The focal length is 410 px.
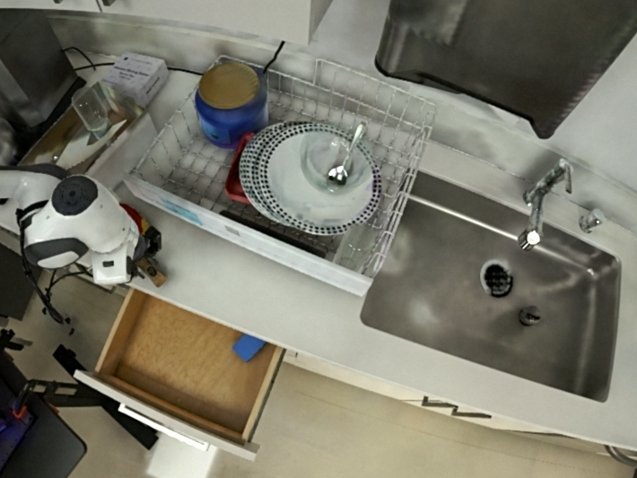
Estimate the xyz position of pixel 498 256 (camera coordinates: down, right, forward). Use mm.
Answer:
(47, 511, 1078)

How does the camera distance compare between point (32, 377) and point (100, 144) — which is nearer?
point (100, 144)

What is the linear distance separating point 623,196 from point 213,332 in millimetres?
1147

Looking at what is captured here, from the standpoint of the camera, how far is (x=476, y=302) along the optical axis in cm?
102.5

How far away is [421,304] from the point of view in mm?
1012

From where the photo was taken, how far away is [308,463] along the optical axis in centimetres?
147.2

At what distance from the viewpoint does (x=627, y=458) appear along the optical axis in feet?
2.66

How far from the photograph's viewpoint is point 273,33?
19.22 inches

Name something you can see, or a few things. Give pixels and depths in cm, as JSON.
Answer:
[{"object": "white dish rack", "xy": [287, 250], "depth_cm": 74.6}]

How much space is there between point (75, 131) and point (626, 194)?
146.8cm

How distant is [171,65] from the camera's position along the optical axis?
1.07 meters

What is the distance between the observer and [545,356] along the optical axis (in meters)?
0.98

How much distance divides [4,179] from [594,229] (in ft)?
4.49

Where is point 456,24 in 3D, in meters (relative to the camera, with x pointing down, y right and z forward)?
(-0.299, 0.195, 0.494)

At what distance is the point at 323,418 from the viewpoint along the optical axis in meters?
1.55

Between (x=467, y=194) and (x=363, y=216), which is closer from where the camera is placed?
(x=363, y=216)

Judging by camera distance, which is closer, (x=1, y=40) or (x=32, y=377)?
(x=1, y=40)

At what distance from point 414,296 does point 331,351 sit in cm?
31.2
